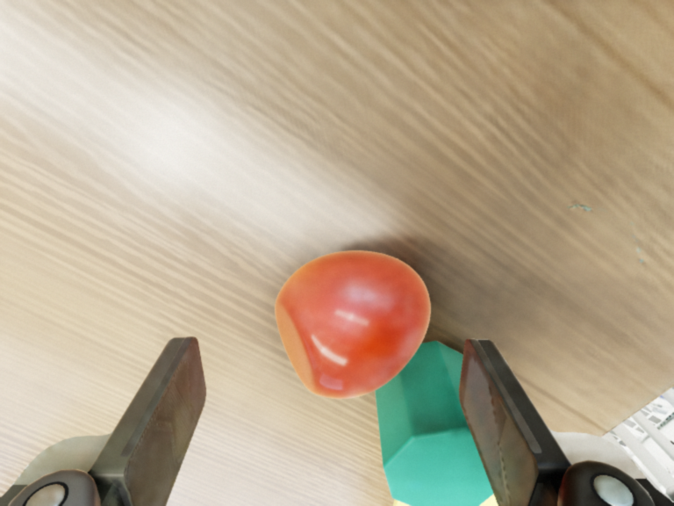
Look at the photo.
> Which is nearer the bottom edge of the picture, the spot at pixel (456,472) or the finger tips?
The spot at pixel (456,472).
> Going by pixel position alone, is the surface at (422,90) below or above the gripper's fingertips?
Above.
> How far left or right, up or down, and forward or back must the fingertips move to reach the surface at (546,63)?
58mm right / 73mm up / 31mm forward.
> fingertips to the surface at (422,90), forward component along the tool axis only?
31mm.
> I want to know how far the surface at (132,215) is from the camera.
125mm.
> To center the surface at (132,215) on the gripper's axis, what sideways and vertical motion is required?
65mm left / 29mm up.
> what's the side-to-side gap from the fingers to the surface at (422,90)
25mm right.
